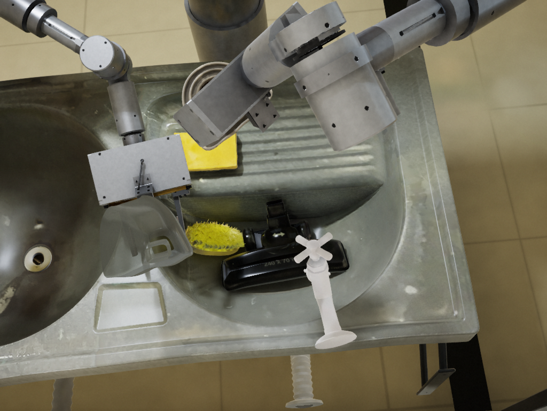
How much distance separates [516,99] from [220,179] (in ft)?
4.21

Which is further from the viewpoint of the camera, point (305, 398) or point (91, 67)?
point (305, 398)

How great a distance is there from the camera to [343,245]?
128.0 centimetres

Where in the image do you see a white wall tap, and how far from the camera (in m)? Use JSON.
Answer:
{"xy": [330, 319], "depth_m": 0.826}

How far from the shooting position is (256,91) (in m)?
0.60

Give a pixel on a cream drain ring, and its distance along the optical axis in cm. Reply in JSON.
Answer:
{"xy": [44, 256], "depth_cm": 133.8}

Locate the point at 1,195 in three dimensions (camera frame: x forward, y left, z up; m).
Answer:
(1.360, 0.571, 0.021)

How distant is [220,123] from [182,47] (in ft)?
5.79

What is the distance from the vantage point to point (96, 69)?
96.3 centimetres

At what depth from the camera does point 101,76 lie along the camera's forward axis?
3.318 feet

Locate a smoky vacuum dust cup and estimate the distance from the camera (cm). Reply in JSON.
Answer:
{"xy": [125, 252], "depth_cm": 96.8}

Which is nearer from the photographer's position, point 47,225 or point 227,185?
point 227,185

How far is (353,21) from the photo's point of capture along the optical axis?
227.1 centimetres

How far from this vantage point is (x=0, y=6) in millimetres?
1003

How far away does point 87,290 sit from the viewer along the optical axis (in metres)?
1.24

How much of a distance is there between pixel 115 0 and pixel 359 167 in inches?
60.19

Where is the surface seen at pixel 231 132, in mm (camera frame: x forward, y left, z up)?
(753, 49, 84)

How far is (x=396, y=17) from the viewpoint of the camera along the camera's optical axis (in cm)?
50.4

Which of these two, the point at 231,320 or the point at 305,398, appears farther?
the point at 305,398

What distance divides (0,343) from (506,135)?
1.59m

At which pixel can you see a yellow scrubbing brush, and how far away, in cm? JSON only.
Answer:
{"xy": [218, 244], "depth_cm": 123.4}
